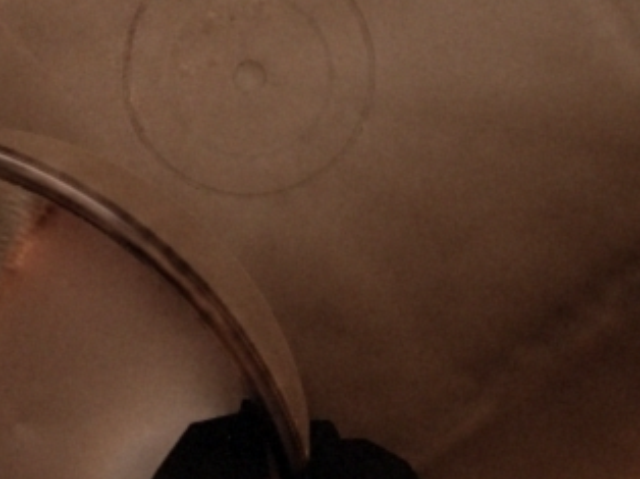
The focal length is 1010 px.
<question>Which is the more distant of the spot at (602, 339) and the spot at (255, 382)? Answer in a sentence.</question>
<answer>I'd go with the spot at (602, 339).</answer>
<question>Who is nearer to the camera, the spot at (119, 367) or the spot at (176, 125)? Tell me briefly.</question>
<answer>Closer: the spot at (119, 367)</answer>
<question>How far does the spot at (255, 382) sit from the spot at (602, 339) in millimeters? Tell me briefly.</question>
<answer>Somewhere around 175 mm.</answer>
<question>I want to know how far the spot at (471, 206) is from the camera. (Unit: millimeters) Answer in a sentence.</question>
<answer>It's 257 mm away.</answer>
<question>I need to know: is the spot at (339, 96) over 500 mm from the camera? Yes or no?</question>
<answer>No.</answer>
